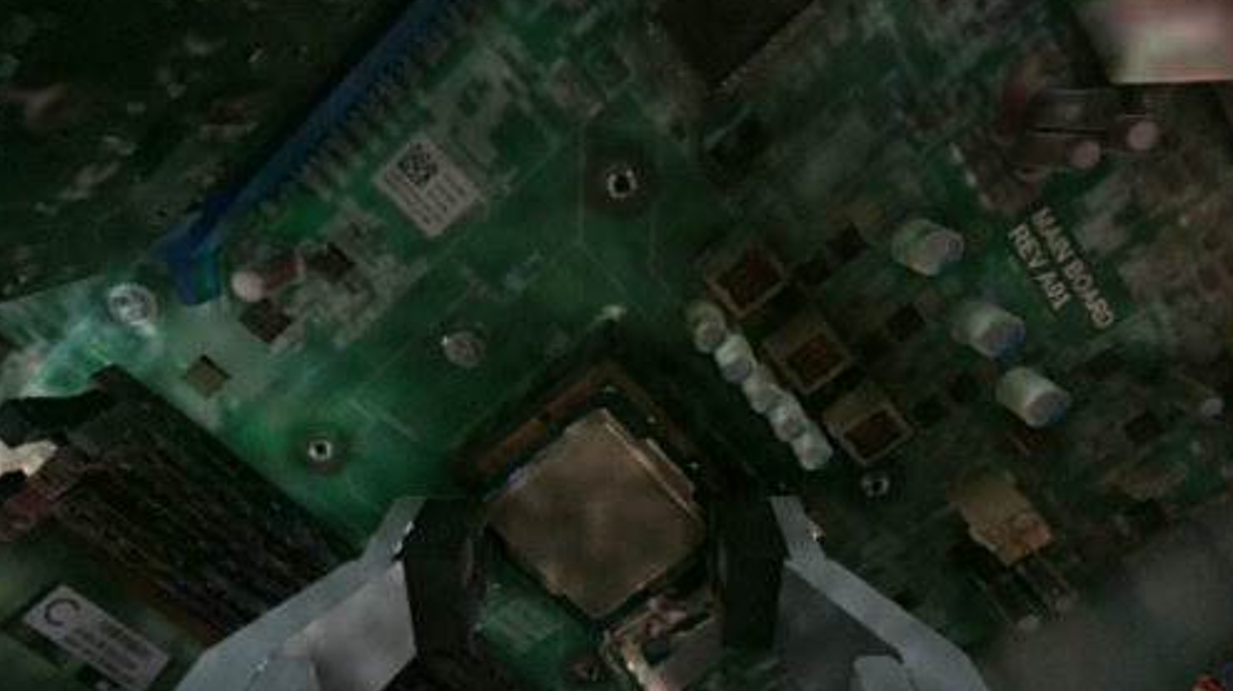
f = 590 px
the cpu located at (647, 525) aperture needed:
3.7cm
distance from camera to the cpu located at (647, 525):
10.1cm
